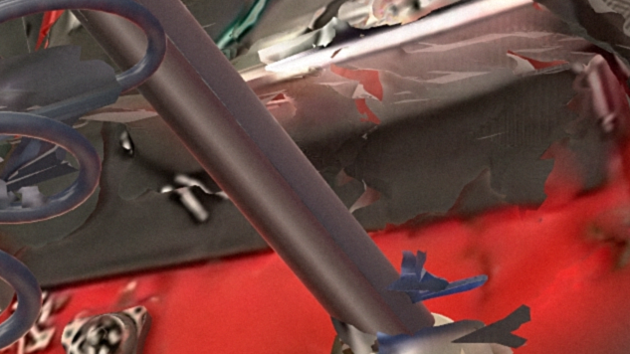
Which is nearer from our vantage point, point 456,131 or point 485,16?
point 485,16

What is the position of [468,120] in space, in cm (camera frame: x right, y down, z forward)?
(12.8, -4.7, 94.4)

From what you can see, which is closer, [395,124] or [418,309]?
[418,309]

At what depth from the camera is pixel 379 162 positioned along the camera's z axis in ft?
3.069

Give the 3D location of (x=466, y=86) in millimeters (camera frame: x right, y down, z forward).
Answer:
(126, -76, 945)

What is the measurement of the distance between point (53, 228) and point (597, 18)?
51.3cm

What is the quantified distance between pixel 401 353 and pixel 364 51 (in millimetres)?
332

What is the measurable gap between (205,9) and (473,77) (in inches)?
13.42

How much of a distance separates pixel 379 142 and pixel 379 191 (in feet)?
0.133

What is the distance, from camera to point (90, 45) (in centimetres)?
103.4

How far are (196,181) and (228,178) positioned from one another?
1.572 ft

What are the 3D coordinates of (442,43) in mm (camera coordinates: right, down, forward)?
(99, -104, 876)

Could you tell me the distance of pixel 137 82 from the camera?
0.471 meters

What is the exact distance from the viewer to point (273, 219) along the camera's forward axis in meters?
0.568

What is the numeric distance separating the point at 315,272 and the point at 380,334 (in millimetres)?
55

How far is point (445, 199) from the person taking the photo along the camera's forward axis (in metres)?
0.924

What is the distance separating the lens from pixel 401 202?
0.928 metres

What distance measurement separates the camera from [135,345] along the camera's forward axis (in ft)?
3.031

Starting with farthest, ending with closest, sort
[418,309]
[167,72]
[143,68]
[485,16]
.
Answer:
[485,16] > [418,309] > [167,72] > [143,68]

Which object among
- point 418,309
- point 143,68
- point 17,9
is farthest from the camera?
point 418,309

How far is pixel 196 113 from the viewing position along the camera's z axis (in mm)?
527

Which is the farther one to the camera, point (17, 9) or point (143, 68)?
point (143, 68)

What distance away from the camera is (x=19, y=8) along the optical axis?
41.7 centimetres
